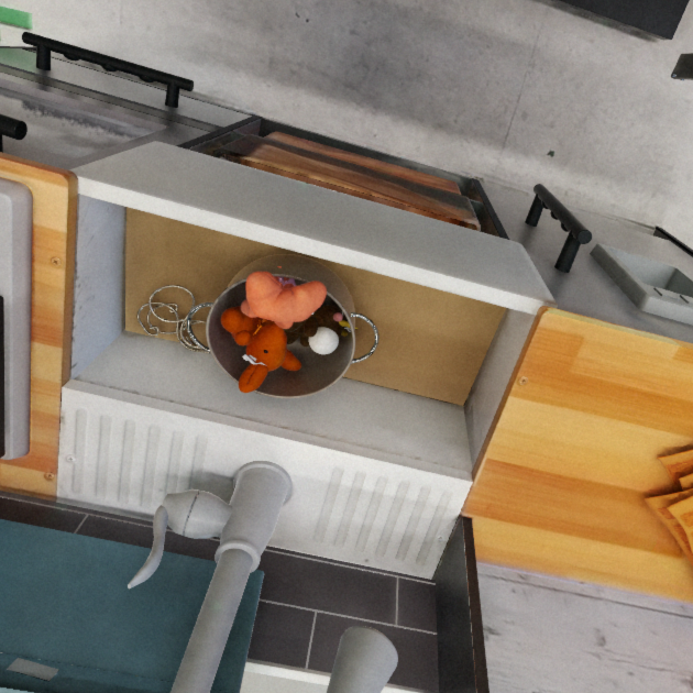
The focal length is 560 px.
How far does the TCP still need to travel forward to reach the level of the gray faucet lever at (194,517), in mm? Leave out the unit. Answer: 268
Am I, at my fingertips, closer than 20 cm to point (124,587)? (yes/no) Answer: No
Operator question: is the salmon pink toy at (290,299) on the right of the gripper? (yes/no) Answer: No
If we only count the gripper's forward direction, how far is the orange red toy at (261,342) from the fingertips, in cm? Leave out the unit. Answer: 35.9
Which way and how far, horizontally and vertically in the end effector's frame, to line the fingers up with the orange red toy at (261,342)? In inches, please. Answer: left: 4.8, down: 3.7
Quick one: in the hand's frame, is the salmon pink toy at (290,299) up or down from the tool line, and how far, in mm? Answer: down: 43
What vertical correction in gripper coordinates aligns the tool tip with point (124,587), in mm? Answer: down: 226
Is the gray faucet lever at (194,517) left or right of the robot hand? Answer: left
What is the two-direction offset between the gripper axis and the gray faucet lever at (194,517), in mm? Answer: left: 153, down: 189
